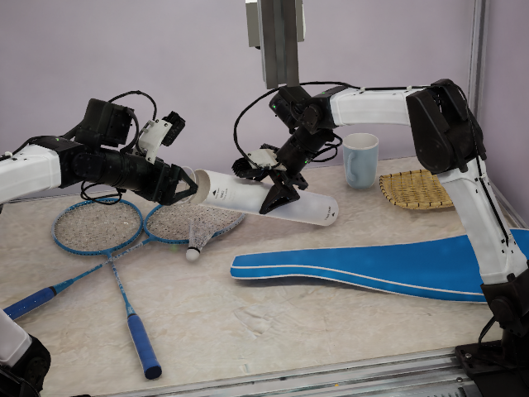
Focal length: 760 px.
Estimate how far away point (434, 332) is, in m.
1.32
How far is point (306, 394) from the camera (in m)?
1.21
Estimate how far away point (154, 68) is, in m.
1.77
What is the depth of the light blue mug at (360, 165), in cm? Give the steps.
Actual size ≈ 13.2 cm
Edge pixels: (360, 133), (360, 189)
Apparent size = 189 − 133 = 56 px
Depth = focal length × actual size / apparent size = 760 × 13.2 / 56 = 179.1 cm
